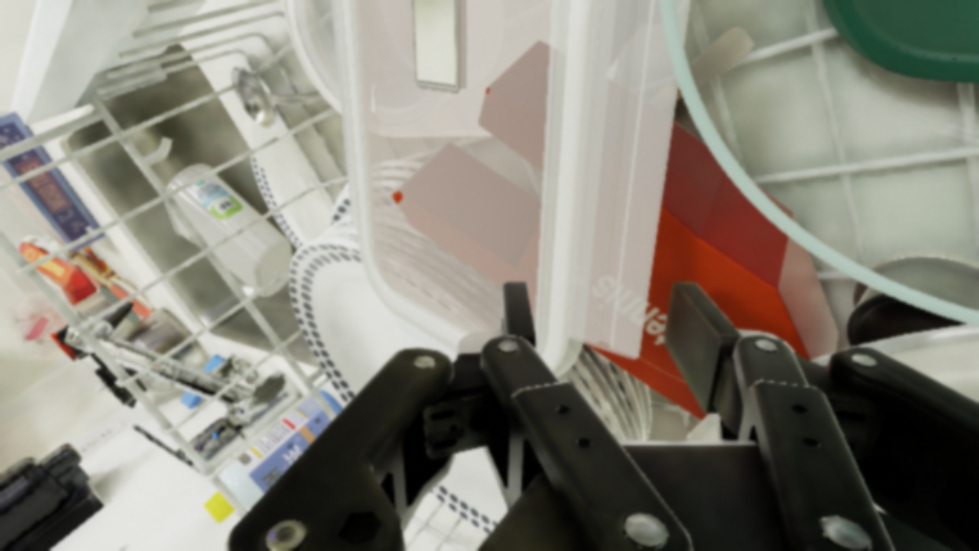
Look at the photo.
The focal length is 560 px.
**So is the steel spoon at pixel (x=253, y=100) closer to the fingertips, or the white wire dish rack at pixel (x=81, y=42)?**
The white wire dish rack.

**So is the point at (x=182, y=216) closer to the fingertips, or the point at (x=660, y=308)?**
The point at (x=660, y=308).

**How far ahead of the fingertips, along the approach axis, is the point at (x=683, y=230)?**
Around 0.019 m.

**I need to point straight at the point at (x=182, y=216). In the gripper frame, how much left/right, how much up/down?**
Left: 0.250 m, then down: 0.043 m.

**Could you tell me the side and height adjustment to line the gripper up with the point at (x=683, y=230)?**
Right: 0.030 m, then up: 0.018 m.

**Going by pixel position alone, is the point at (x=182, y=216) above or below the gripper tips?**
Above.

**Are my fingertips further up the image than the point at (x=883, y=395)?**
Yes.

